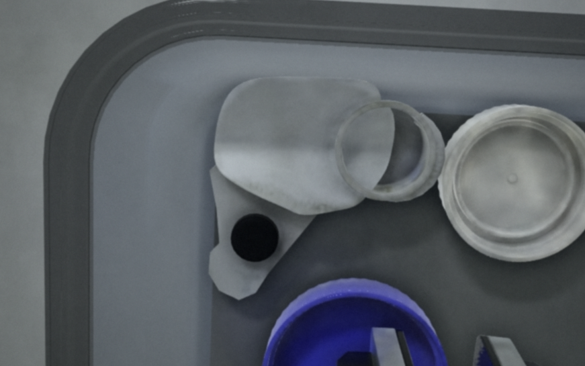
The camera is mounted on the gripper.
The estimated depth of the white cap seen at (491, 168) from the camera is 0.163 m.
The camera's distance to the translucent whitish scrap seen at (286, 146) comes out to 0.161 m.
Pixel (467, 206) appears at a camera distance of 0.165 m.
